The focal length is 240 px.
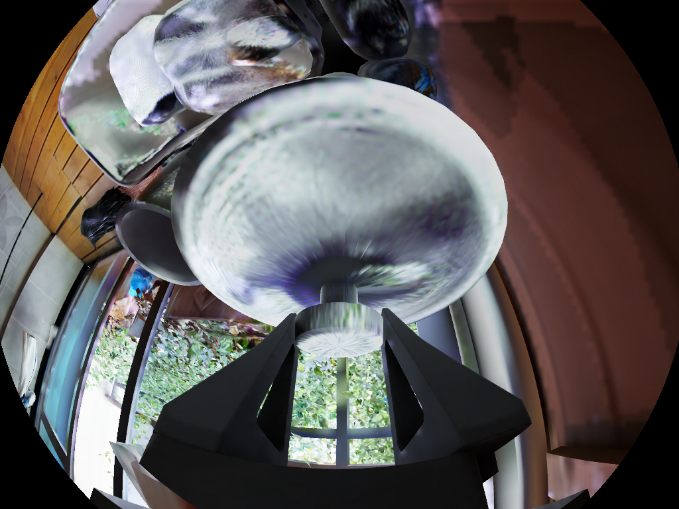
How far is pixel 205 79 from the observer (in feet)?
0.538

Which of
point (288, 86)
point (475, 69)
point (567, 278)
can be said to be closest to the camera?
point (288, 86)

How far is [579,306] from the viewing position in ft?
0.281

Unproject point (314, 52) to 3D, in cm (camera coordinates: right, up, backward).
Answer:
(-2.0, 16.4, -14.6)

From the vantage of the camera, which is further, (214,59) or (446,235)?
(214,59)

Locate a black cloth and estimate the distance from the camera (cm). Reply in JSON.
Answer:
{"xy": [92, 223], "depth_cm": 78.6}

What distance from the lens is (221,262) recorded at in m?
0.115

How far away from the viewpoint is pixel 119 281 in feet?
2.299

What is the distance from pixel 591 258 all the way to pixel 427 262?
9.1cm

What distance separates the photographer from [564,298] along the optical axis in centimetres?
10.2

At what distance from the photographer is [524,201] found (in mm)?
135

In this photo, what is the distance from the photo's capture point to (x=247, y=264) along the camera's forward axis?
109 millimetres

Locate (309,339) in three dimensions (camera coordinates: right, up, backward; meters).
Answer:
(-0.012, -0.035, -0.094)

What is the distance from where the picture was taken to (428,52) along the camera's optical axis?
0.190 m

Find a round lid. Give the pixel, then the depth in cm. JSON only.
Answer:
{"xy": [330, 161], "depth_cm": 7.6}

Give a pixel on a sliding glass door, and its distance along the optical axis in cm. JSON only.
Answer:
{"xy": [95, 301], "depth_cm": 70.6}

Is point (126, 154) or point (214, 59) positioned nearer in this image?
point (214, 59)

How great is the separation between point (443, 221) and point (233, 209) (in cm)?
8.6

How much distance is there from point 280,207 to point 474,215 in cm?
8.3

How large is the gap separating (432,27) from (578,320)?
0.864 feet
